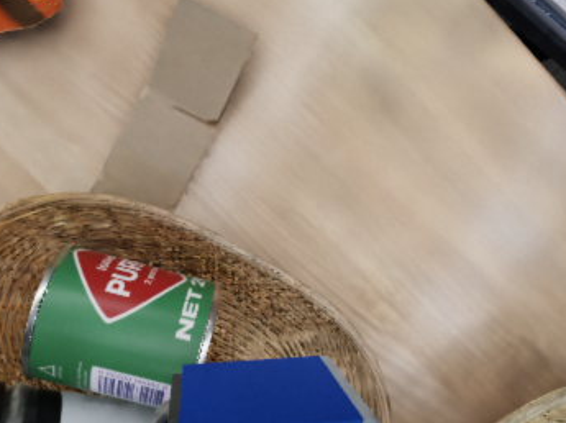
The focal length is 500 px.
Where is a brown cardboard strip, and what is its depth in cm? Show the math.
Position in the image: (173, 122)
Opposite edges: (141, 95), (215, 129)
Size in pixels = √((215 - 141)² + (129 - 95)²) = 81 px
True size ≈ 4.3 cm
Depth = focal length × true size / size in pixels = 500 × 4.3 / 81 = 26.5 cm
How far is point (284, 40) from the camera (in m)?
0.26
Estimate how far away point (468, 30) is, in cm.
26.0
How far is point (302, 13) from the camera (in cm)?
25.9
